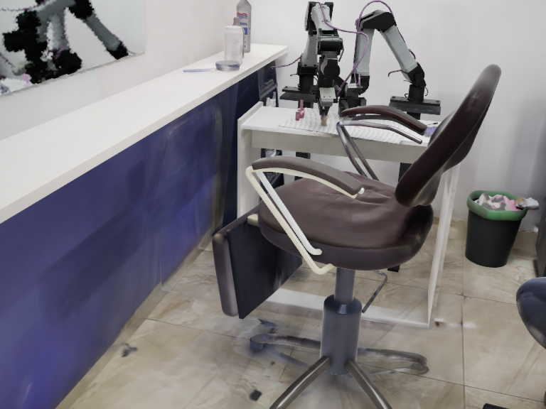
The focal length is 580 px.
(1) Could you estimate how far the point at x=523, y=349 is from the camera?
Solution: 216cm
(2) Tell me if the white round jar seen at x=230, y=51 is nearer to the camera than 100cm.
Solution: no
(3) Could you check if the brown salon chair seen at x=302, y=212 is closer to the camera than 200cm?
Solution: yes
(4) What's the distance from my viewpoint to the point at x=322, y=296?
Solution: 245cm
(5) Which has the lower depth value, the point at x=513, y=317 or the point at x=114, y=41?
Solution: the point at x=114, y=41
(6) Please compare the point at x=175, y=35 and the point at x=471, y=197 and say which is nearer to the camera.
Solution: the point at x=175, y=35
